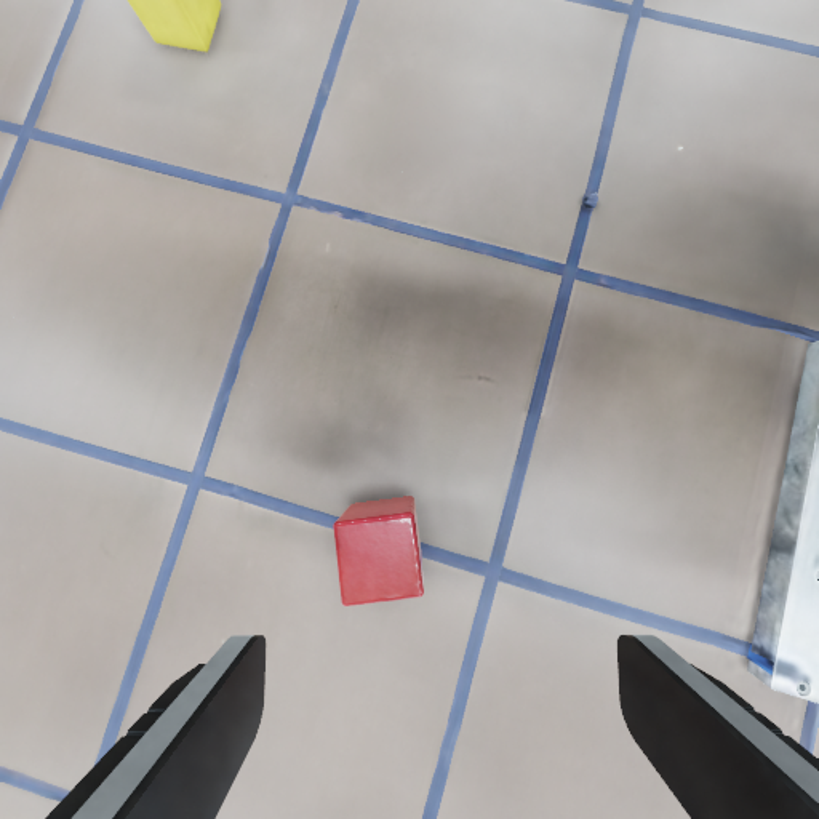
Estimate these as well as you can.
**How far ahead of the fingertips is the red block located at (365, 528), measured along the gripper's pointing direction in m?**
0.10

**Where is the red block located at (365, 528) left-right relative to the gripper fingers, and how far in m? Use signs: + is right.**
-0.03

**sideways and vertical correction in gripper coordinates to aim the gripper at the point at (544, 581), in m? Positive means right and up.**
(0.09, -0.05)

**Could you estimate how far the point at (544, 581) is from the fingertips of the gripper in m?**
0.18

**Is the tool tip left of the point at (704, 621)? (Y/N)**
Y.

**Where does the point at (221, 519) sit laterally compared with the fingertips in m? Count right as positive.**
-0.15

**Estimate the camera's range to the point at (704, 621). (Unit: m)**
0.21

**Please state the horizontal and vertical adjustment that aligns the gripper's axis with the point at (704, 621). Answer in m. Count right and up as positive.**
(0.21, -0.08)

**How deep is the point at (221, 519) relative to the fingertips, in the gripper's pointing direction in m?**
0.15

